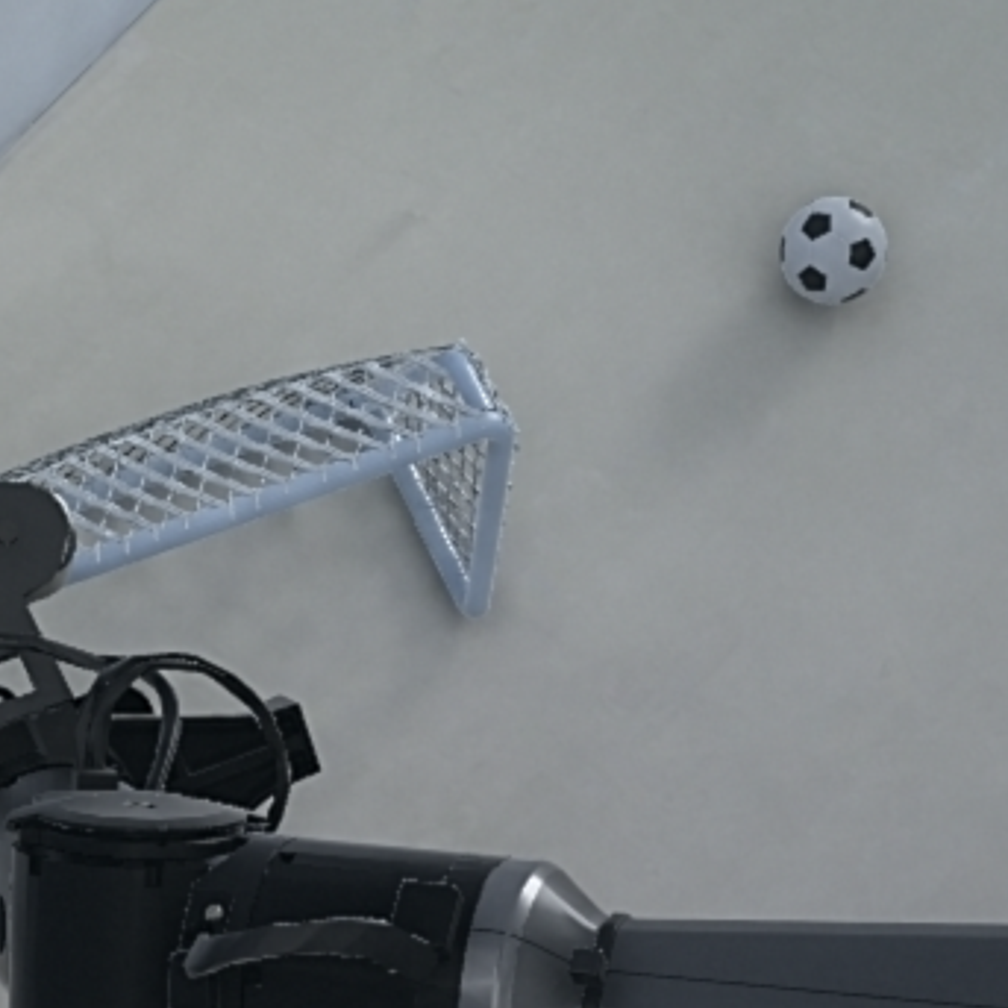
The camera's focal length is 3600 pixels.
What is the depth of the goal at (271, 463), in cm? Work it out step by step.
Physical size ≈ 13.3 cm
Opposite edges: (65, 447), (511, 482)
Size in pixels = √((511 - 65)² + (482 - 447)²) = 447 px
Depth = focal length × physical size / size in pixels = 3600 × 13.3 / 447 = 107.1 cm
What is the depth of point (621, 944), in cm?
74.6
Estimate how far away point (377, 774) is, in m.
1.129
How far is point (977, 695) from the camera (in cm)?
114.1
